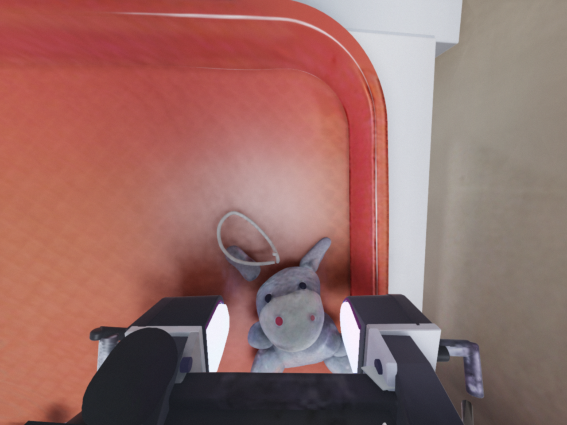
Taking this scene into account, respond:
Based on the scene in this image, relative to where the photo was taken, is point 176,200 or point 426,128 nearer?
point 176,200

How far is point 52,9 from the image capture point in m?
0.086

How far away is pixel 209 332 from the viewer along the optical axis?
0.287 ft

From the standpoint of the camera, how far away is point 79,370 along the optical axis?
0.123 meters

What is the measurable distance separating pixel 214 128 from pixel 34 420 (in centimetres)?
19.3

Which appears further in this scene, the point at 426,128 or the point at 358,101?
the point at 426,128

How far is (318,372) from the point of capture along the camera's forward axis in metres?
0.148

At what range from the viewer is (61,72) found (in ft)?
0.333

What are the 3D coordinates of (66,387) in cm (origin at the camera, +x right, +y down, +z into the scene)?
(-12.3, 9.9, 12.4)

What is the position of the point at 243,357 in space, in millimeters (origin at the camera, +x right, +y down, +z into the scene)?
(-25, 92, 138)

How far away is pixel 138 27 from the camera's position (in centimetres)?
9.4

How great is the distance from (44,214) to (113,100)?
66 millimetres

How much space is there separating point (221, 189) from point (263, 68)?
67 millimetres

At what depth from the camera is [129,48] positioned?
10.0 centimetres

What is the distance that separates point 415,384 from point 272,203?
0.095 meters

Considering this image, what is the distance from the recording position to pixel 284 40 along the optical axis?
4.17 inches

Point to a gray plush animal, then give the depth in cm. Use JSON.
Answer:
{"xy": [295, 322], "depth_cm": 9.6}
